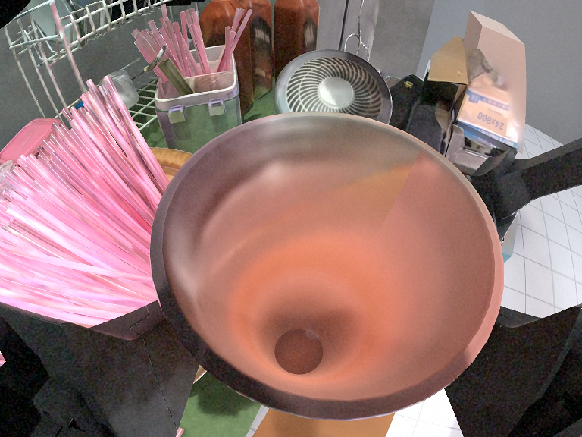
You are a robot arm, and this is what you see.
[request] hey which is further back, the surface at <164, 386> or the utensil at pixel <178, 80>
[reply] The utensil at pixel <178, 80>
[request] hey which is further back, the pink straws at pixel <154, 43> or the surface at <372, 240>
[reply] The pink straws at pixel <154, 43>
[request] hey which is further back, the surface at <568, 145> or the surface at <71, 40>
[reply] The surface at <71, 40>
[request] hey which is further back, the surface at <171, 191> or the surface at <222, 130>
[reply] The surface at <222, 130>
